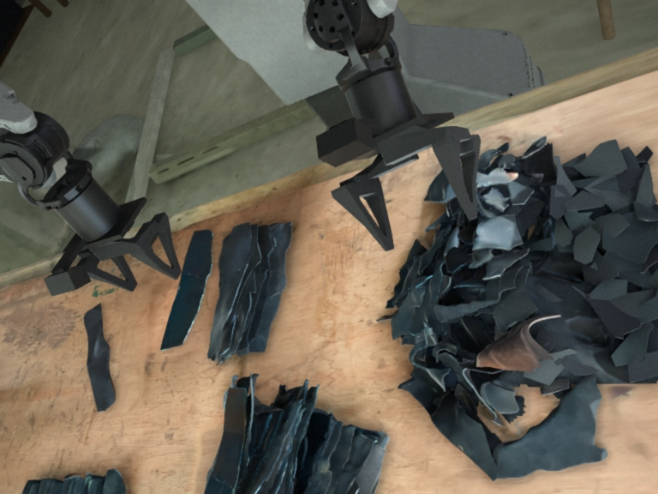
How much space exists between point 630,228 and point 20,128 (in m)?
0.64

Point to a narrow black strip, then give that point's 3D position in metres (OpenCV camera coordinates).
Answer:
[98, 354], at (-0.350, 0.163, 1.171)

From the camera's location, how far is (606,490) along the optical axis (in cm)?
67.7

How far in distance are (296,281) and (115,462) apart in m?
0.34

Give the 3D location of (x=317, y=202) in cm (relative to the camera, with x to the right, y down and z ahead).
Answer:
(-1.6, -6.2, 108.5)

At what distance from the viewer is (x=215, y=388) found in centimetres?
100.2

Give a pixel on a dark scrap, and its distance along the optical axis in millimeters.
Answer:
(418, 314), 857 millimeters

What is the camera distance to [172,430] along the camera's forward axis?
3.293ft

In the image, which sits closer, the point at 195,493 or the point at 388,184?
the point at 195,493

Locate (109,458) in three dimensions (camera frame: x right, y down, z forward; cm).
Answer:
(-29.7, 28.5, 104.1)

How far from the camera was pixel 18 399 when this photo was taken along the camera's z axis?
4.023 feet

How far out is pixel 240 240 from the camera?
1.10 metres

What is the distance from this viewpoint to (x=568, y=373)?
744 millimetres

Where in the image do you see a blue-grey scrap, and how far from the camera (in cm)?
(486,180), 87.2 cm

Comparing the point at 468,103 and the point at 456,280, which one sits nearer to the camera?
the point at 456,280

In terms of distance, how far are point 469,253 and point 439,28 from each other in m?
0.93

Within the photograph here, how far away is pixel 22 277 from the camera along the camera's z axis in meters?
1.45

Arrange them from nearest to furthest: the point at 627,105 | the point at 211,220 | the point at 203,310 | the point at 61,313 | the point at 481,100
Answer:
the point at 627,105, the point at 203,310, the point at 211,220, the point at 61,313, the point at 481,100

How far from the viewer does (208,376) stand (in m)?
1.02

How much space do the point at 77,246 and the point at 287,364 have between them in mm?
288
